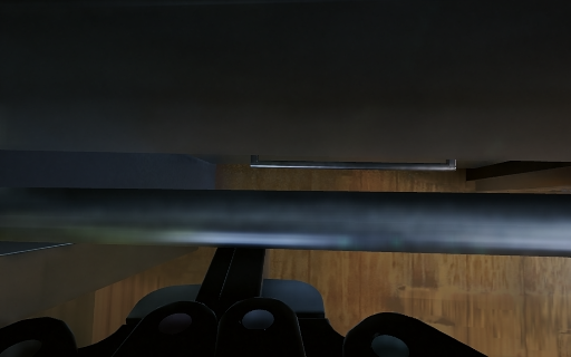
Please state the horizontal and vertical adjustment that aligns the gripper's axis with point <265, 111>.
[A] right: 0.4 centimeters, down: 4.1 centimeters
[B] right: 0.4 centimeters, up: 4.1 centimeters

[B] right: 0.4 centimeters, up: 4.1 centimeters

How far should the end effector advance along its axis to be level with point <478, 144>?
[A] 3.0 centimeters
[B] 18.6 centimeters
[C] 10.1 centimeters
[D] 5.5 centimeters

[D] 5.5 centimeters

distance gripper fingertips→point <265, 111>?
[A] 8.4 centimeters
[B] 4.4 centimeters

[B] 4.4 centimeters

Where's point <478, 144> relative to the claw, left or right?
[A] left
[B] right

[B] right

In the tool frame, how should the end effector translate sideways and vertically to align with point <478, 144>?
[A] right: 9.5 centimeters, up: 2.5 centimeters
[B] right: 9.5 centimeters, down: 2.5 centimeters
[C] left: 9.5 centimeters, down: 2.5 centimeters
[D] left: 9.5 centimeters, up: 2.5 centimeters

[A] right: 9.5 centimeters, up: 2.5 centimeters

